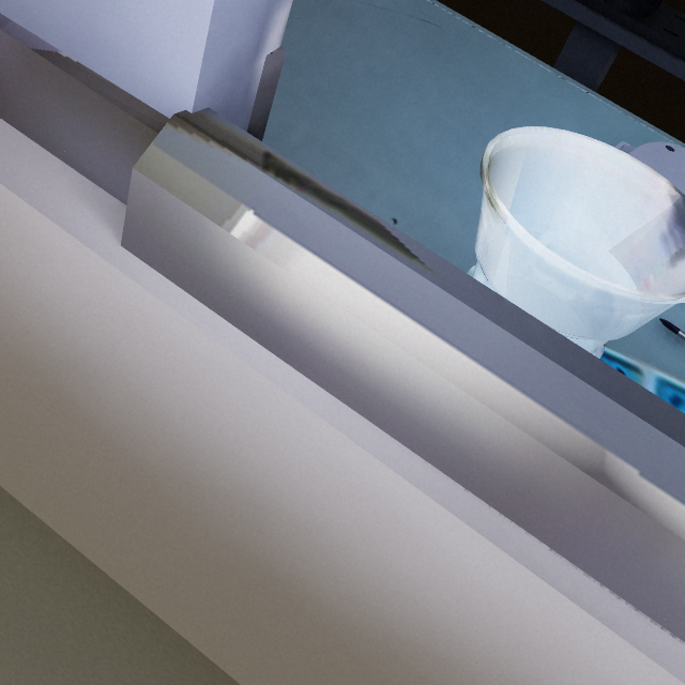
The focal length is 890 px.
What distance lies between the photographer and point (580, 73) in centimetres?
82.0

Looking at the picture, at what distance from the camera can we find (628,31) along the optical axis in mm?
764

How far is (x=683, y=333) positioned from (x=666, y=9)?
41.8cm

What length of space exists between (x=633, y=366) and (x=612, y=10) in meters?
0.446

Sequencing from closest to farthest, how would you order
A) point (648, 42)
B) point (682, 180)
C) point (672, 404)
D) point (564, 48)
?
point (672, 404), point (682, 180), point (648, 42), point (564, 48)

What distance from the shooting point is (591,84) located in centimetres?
82.1

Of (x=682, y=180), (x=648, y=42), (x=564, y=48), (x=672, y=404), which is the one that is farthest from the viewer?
(x=564, y=48)

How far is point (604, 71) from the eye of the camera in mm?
820

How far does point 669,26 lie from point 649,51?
0.035 m

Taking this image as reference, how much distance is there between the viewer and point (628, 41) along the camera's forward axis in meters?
0.765

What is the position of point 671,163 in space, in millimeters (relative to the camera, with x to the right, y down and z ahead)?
(217, -118, 588)

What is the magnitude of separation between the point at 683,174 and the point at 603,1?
0.849 ft

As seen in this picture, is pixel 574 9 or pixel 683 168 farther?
pixel 574 9

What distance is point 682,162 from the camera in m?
0.593

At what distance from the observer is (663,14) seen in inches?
30.93

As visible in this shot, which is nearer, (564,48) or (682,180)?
(682,180)

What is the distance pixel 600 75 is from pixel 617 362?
46.7cm

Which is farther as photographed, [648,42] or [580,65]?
[580,65]

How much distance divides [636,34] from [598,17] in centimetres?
3.5

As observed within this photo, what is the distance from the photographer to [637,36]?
2.499 feet

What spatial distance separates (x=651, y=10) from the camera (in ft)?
2.512

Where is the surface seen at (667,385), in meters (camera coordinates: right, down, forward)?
(0.160, 0.021, 0.439)

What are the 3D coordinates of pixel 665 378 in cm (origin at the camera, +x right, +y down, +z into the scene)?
(16.0, 1.8, 44.2)
